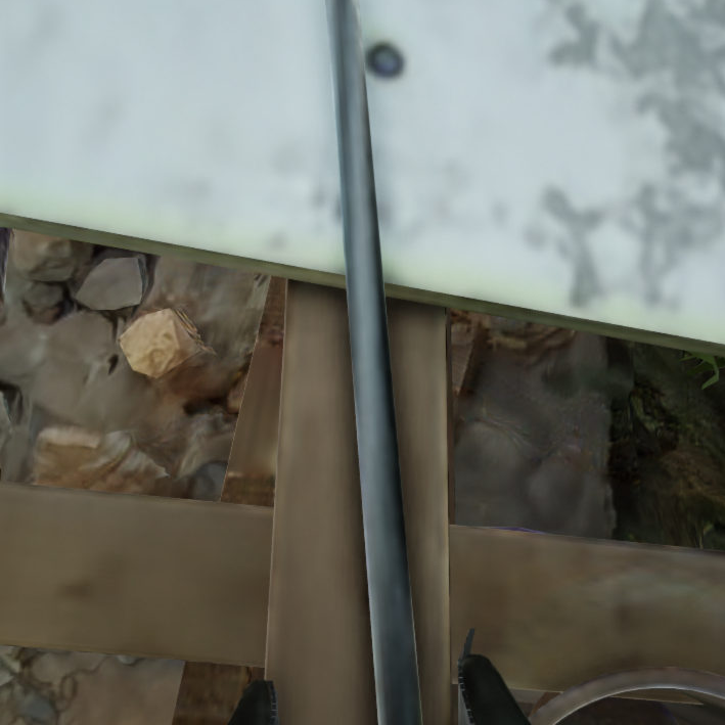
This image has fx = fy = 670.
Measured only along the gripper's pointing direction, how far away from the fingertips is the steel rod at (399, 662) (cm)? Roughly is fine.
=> About 1 centimeter.
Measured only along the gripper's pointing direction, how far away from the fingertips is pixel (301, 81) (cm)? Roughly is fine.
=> About 8 centimeters.
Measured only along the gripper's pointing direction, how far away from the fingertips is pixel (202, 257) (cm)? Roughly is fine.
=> About 6 centimeters.
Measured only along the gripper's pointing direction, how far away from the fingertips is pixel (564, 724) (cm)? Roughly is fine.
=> About 7 centimeters.
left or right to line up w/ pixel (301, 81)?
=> Left.
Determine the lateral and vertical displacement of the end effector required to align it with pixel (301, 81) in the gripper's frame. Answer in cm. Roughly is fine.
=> It's 1 centimeter to the left and 8 centimeters up in the gripper's frame.
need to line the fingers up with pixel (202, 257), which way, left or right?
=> Left.
